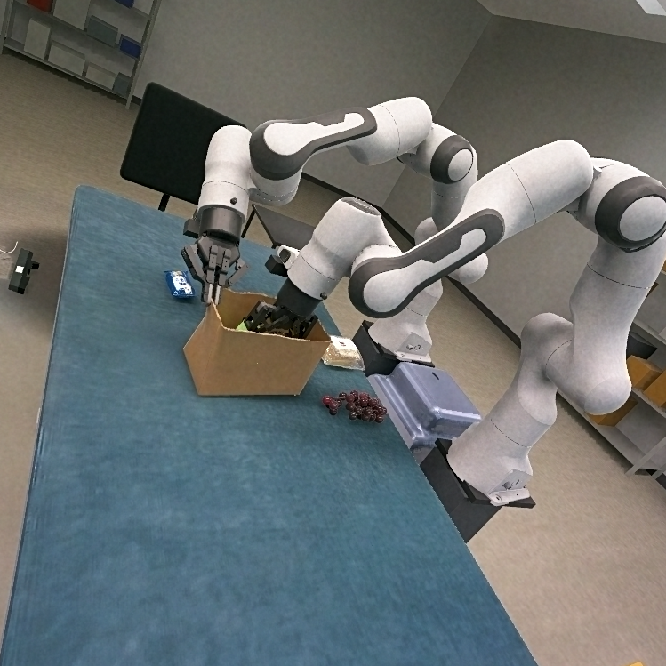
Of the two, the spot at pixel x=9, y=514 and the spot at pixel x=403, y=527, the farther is the spot at pixel x=9, y=514.
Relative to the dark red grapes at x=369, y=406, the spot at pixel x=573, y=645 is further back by 86.5 centimeters.
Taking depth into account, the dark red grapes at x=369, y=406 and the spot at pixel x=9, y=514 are 102.0 centimeters apart.
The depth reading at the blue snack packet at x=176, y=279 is 109.5 centimeters.
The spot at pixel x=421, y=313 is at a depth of 137.0 centimeters.
